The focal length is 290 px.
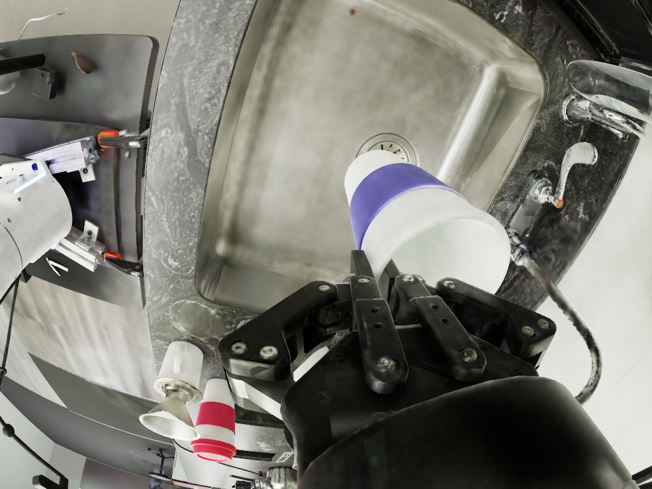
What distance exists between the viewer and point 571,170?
35.2 cm

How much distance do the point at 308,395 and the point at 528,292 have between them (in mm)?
482

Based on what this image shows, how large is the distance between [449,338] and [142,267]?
586mm

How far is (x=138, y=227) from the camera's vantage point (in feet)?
1.619

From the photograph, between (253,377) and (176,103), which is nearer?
(253,377)

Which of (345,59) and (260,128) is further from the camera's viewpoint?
(260,128)

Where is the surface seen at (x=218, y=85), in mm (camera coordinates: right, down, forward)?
(-118, -174, 272)

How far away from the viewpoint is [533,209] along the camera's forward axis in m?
0.385

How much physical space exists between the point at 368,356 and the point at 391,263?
0.260 ft

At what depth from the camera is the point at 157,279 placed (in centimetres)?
40.8

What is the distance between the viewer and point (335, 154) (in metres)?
0.480

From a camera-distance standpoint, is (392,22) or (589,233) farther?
(392,22)

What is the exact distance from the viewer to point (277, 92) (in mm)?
408

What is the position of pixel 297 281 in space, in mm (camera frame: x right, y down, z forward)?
(-55, 72, 563)

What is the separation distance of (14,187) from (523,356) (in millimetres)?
630

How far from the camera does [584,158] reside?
252 millimetres

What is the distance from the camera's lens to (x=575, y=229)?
0.335 meters
